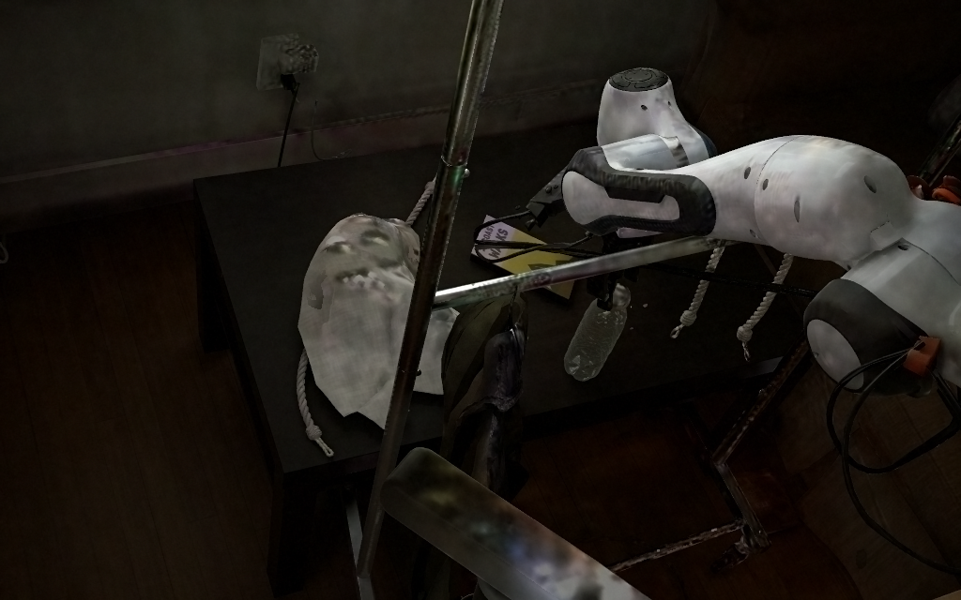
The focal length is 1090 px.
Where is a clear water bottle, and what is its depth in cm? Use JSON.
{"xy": [587, 347], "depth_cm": 158.9}
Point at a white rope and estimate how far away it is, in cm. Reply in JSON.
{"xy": [744, 337], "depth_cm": 150.0}
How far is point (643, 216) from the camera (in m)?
1.12
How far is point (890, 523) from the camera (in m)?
1.92
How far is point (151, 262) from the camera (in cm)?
220.6
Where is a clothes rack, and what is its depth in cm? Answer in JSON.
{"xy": [425, 288], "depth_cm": 115.1}
